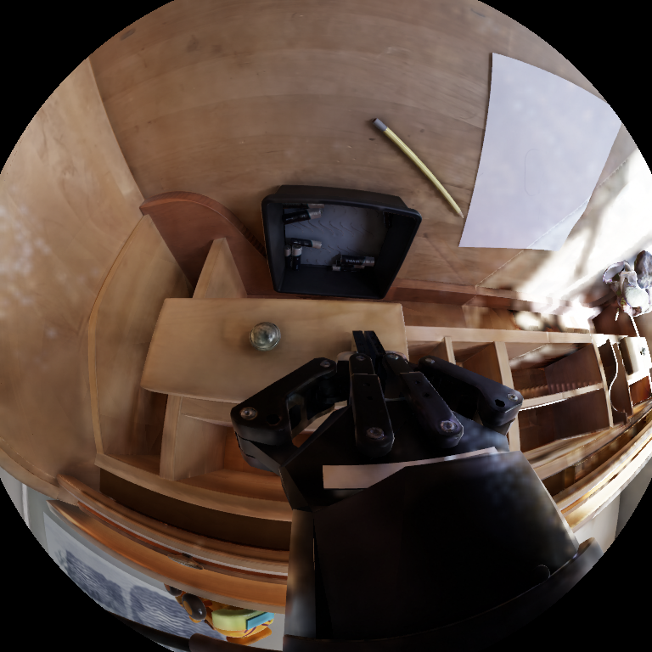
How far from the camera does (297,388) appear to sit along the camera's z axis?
100mm

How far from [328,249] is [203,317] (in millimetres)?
222

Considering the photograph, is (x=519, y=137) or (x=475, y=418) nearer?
(x=475, y=418)

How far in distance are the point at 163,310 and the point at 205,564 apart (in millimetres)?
223

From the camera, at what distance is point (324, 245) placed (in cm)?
34.4

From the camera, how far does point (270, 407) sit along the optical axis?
0.286ft

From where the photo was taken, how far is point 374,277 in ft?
1.26

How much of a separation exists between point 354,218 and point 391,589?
0.33 m

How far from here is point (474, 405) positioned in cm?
10.5

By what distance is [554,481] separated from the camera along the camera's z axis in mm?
173

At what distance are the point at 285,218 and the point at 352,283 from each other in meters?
0.15

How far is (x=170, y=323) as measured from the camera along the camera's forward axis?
17.9cm

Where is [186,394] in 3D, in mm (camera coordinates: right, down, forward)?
(-101, 50, 156)

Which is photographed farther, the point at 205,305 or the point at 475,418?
the point at 205,305

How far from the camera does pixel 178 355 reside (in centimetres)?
16.7

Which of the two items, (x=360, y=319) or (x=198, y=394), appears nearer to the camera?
(x=198, y=394)

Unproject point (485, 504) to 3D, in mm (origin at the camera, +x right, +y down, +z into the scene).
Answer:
(26, 29, 27)
